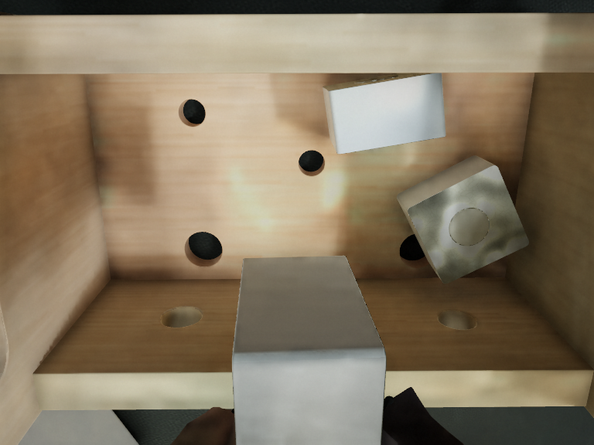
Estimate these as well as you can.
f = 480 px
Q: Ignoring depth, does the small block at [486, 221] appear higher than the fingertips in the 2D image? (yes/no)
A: yes
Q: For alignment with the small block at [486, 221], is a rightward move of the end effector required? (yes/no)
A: yes
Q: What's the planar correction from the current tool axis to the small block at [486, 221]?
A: right: 0.073 m / down: 0.014 m
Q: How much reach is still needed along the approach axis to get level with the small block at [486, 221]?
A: 0.107 m
